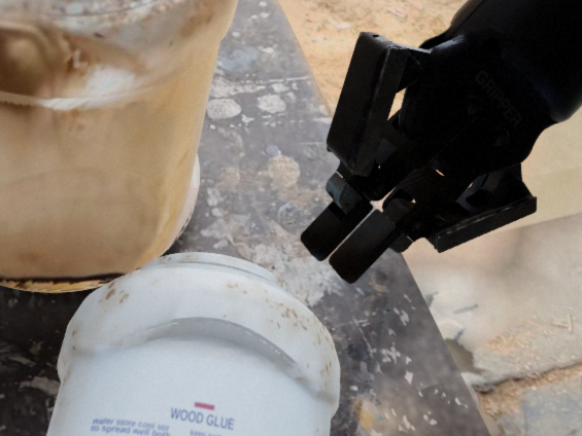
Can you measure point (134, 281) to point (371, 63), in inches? 5.6
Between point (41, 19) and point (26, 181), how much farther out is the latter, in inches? 2.6
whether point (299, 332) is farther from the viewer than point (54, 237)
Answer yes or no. No
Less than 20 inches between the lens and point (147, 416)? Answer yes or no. Yes
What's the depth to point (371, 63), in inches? 13.7
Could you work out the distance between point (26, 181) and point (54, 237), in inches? 1.8
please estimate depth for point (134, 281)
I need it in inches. 13.3
